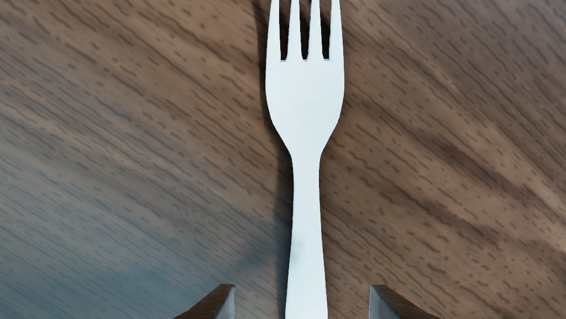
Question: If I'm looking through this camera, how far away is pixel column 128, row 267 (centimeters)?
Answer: Its depth is about 23.5 cm.

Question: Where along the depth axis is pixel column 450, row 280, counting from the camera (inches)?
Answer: I'd estimate 9.3 in.

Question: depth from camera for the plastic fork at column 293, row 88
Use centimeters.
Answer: Depth: 19.2 cm.

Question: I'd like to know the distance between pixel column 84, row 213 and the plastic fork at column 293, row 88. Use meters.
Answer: That's roughly 0.100 m.

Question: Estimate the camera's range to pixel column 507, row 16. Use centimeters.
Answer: It's 18.2 cm away.

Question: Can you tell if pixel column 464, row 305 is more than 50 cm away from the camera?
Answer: No.

